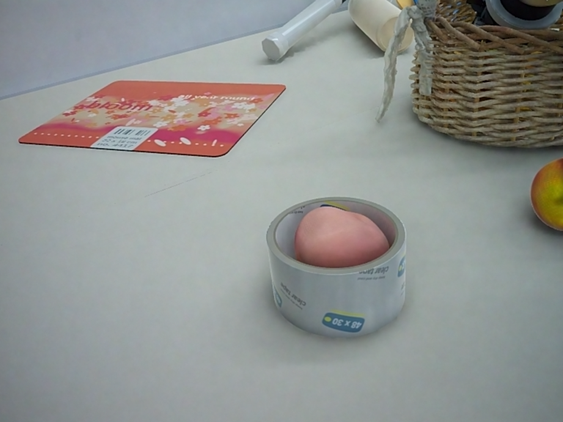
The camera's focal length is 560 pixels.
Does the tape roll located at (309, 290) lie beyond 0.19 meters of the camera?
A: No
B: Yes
B
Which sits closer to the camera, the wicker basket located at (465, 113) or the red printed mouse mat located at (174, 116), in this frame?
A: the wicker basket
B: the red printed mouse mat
A
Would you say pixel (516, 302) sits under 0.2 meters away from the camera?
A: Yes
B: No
B
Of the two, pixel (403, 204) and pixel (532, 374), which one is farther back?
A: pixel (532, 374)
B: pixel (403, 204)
B
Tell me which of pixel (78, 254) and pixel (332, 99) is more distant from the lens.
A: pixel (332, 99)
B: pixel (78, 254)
A
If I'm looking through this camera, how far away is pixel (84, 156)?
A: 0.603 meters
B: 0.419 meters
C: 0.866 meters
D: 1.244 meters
A
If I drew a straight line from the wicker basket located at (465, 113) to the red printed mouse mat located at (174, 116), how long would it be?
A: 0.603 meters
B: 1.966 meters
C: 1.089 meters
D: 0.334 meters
D
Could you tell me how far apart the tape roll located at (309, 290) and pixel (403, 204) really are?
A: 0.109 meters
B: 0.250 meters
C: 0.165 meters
C
